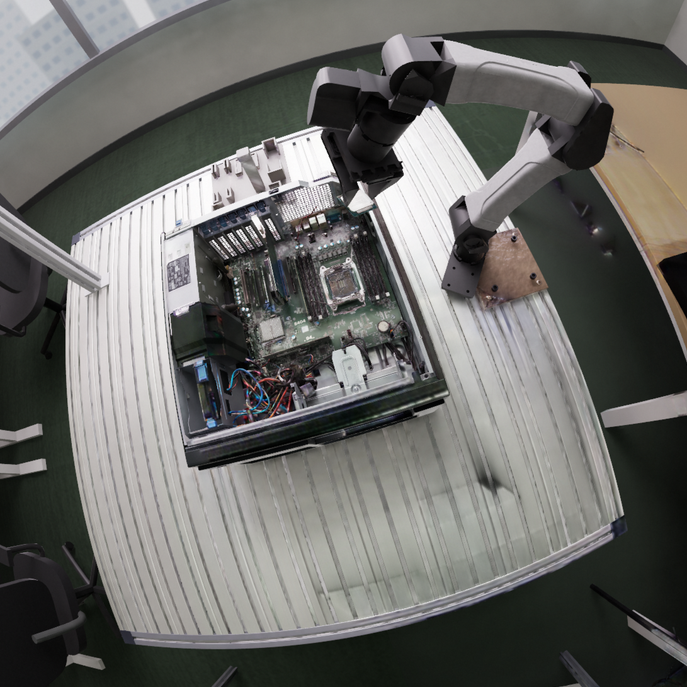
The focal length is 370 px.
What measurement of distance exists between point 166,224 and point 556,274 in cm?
163.6

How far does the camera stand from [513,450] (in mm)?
619

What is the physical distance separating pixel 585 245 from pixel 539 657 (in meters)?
2.036

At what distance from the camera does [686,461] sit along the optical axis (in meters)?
1.185

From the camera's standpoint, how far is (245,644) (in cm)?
57.6

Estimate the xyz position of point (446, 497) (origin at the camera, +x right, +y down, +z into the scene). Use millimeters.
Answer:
(187, 284, 615)

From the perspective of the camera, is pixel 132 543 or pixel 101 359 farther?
pixel 101 359

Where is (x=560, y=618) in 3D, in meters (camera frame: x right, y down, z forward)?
(0.957, 1.241, 1.115)

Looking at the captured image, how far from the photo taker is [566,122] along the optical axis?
329 millimetres

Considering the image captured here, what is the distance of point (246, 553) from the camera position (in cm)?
63.3

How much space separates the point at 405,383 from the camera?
509 millimetres

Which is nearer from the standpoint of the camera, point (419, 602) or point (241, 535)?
point (419, 602)

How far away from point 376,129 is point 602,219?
1873 millimetres

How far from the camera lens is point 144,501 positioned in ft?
2.253

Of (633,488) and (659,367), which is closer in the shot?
(633,488)

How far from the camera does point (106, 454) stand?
0.727m

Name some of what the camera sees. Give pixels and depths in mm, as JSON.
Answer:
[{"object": "open computer case", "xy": [268, 313], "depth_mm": 734}]

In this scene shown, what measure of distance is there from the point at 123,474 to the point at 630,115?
1.948 m
